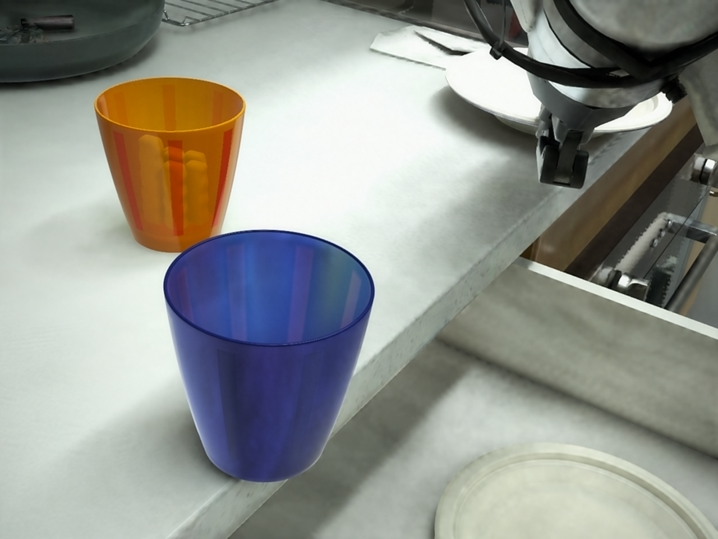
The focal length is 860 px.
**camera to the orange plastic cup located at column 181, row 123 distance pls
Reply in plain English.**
About 50.4cm from the camera.

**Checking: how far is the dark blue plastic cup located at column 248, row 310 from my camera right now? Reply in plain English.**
Maybe 36.4cm.

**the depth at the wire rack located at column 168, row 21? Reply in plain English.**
Maybe 81.4cm.

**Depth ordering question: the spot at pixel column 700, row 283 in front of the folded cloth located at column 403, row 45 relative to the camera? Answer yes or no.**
no

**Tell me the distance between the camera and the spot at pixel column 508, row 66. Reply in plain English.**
Approximately 74.8cm.

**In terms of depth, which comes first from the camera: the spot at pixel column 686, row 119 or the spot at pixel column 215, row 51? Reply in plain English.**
The spot at pixel column 215, row 51 is closest.

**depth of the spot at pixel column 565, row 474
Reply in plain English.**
The spot at pixel column 565, row 474 sits about 57.3cm away.

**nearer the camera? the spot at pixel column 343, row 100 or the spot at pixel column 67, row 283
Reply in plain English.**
The spot at pixel column 67, row 283 is nearer the lens.

